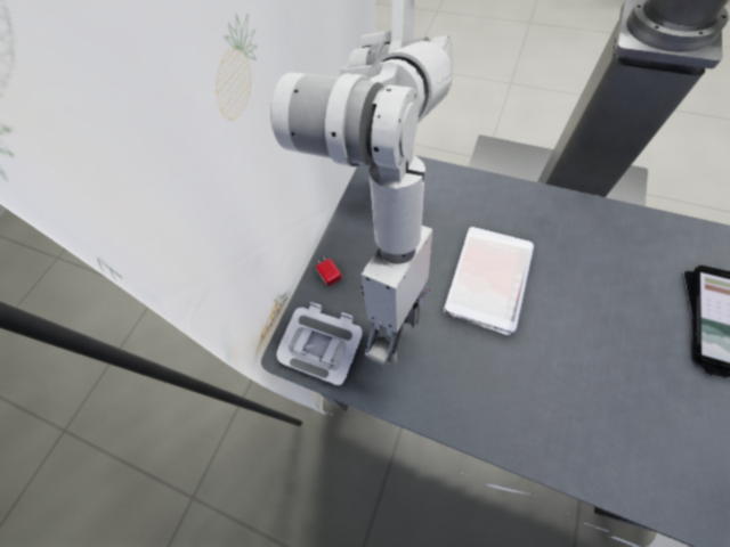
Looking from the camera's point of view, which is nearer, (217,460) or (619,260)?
(619,260)

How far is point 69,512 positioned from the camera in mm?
1277

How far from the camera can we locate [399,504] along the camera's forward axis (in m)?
1.208

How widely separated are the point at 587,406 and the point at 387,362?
398 mm

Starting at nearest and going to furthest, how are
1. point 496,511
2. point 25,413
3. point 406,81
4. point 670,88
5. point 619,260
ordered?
point 406,81
point 670,88
point 619,260
point 496,511
point 25,413

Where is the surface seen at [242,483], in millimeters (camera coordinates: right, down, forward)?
(-426, 732, 1273)

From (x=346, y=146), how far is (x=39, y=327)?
35.2 cm

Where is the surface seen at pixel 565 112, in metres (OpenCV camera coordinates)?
(1.062, -0.856, 1.942)

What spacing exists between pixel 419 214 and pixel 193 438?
1.399 m

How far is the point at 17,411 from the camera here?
4.765ft

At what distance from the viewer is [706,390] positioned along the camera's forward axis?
0.615 metres

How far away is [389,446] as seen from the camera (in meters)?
1.289

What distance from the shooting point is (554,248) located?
2.483 feet

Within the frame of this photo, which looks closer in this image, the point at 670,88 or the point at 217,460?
the point at 670,88

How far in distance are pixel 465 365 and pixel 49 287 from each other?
76.99 inches

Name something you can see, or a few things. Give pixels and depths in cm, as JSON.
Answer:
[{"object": "red plug charger", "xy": [325, 267], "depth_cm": 75.4}, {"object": "white folded tablet stand", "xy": [327, 336], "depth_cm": 70.5}]

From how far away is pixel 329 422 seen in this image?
1.341m

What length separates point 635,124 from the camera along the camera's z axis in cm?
69.9
